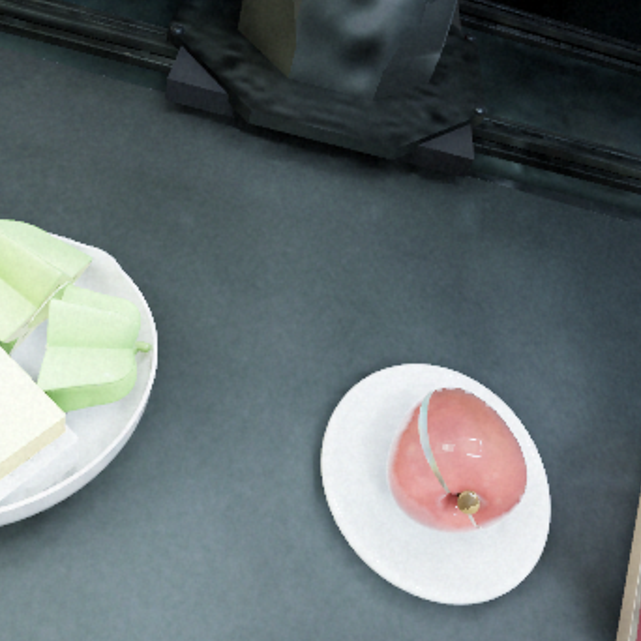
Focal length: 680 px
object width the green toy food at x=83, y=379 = 31 millimetres
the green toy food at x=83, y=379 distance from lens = 237 millimetres
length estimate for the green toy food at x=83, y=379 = 44 millimetres
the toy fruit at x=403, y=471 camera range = 249 millimetres
